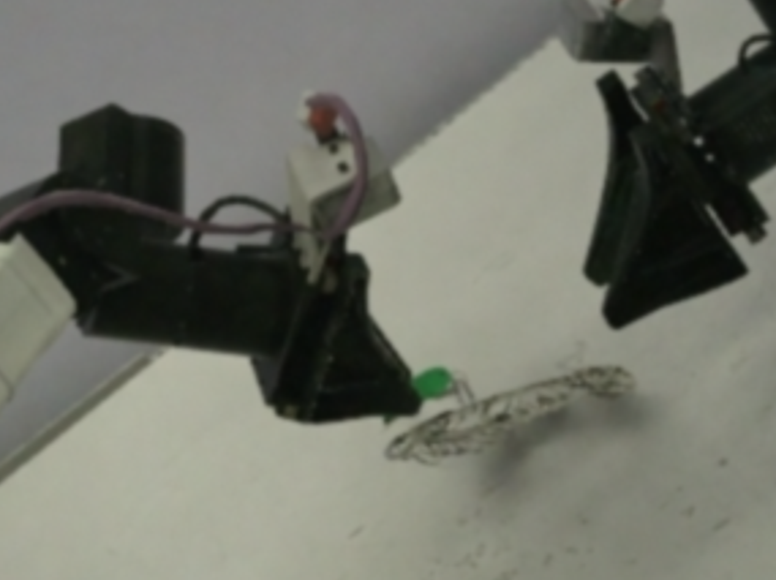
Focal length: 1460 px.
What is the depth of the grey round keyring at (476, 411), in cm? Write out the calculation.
Physical span ≈ 13.9 cm
Edge pixels: (387, 447), (587, 367)
Apparent span = √((587 − 387)² + (447 − 367)²) = 215 px
Depth = focal length × physical span / apparent span = 1460 × 13.9 / 215 = 94.4 cm
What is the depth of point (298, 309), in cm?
77.8
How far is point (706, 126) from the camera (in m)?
0.742
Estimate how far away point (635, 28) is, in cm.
73.2
